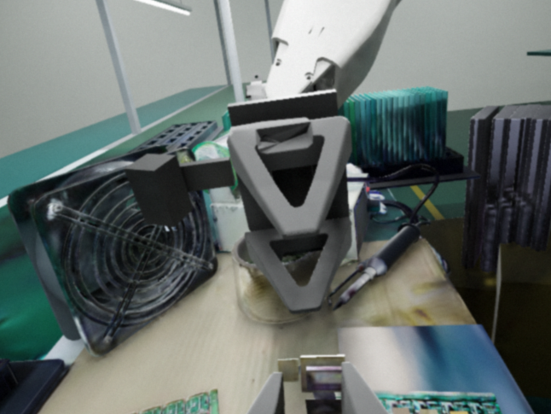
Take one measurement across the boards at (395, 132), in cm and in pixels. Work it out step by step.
Physical size ~ 13.4 cm
Edges: (391, 91), (399, 160)
Apparent size = sqrt((399 - 391)**2 + (160 - 91)**2) = 69 px
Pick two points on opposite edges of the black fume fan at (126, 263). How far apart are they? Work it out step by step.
Physical size ~ 16.9 cm
Edges: (95, 163), (145, 325)
Apparent size = sqrt((145 - 95)**2 + (325 - 163)**2) = 170 px
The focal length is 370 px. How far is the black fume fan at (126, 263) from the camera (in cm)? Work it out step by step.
Distance from the camera = focal length * physical size / apparent size = 370 * 16.9 / 170 = 36.8 cm
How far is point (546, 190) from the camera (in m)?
0.978
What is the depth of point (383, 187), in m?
0.656
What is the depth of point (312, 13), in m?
0.326
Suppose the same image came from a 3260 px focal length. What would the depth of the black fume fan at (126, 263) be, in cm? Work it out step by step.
Distance from the camera = focal length * physical size / apparent size = 3260 * 16.9 / 170 = 324.1 cm
